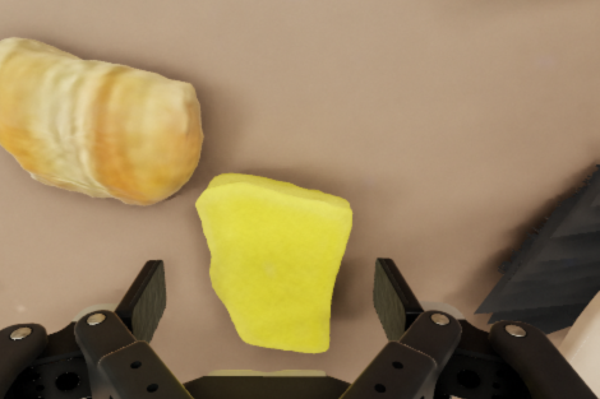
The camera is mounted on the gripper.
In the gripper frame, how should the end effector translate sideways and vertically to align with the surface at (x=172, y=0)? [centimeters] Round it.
left 4, up 11
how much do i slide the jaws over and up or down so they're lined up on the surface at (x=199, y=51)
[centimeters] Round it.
left 3, up 9
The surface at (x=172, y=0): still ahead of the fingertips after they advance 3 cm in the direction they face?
No
